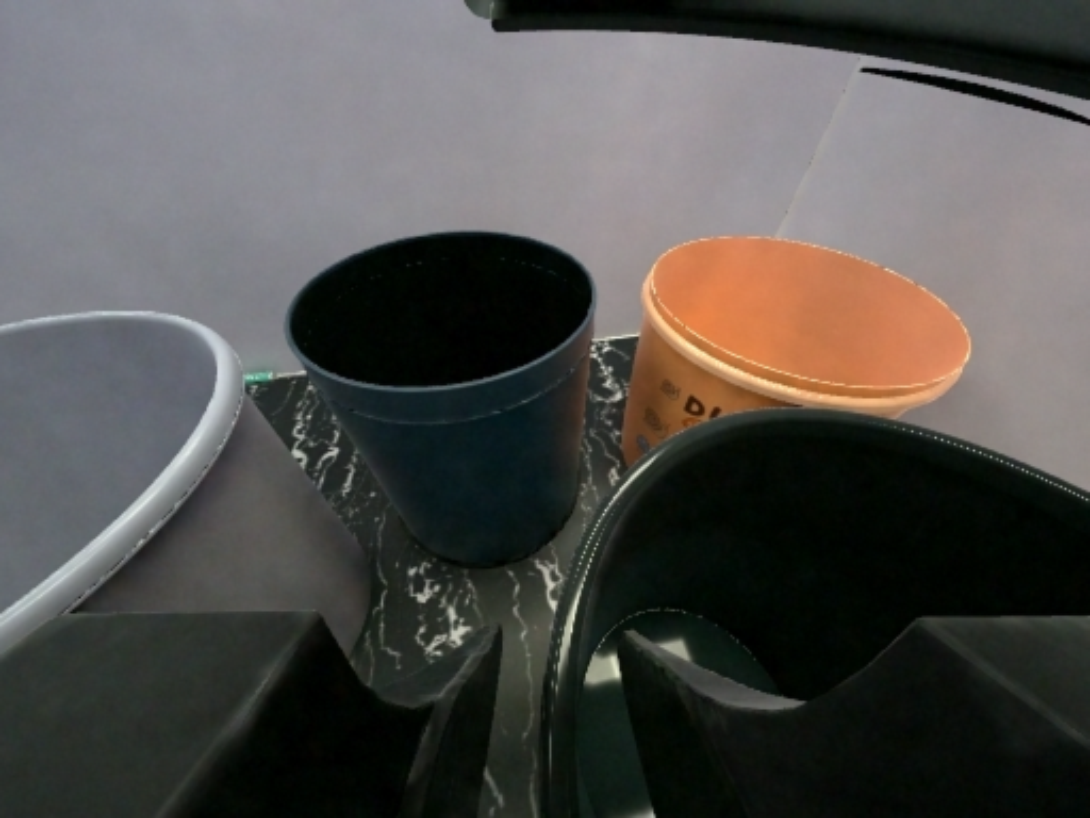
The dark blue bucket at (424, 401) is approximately 21.6 cm in width.
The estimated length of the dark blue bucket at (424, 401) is 33.3 cm.
